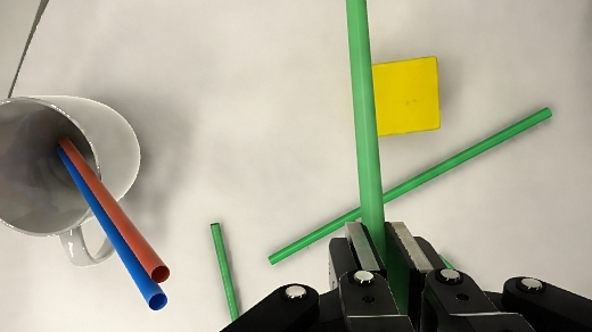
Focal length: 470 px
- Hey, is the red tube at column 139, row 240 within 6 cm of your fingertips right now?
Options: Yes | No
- No
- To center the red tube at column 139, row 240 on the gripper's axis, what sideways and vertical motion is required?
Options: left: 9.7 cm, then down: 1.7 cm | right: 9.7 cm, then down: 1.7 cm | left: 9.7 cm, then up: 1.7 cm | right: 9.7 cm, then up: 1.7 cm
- left: 9.7 cm, then down: 1.7 cm
